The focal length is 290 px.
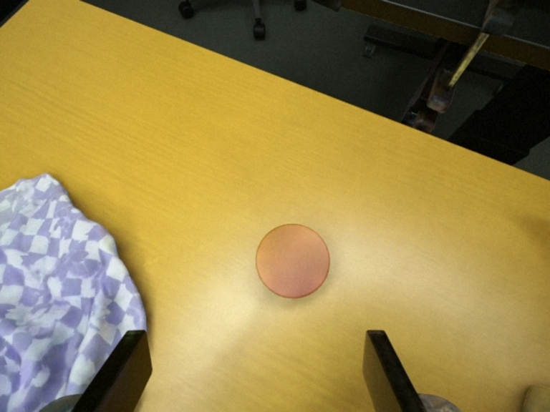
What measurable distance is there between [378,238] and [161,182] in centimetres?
21.0

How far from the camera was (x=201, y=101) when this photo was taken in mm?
312

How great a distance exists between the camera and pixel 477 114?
16.51 inches

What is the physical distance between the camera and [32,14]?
0.366 metres

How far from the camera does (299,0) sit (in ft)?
4.324

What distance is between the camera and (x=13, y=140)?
30.6cm

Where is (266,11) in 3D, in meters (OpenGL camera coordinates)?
(-0.042, 0.924, -1.382)

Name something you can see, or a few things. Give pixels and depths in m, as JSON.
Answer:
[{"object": "office chair", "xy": [258, 32], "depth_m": 1.280}]

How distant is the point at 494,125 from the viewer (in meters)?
0.382

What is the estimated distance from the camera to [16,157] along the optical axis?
11.78 inches

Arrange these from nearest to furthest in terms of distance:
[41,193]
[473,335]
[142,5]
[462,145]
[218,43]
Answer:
1. [473,335]
2. [41,193]
3. [462,145]
4. [218,43]
5. [142,5]

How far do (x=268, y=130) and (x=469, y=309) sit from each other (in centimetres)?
23.7

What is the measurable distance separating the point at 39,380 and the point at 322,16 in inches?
62.01

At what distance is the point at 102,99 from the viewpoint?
318 mm

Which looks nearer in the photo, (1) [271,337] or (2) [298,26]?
(1) [271,337]

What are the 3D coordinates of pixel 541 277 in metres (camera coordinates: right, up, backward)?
(0.220, -0.059, -0.241)

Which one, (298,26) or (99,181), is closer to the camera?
(99,181)

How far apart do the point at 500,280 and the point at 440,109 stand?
0.511 feet
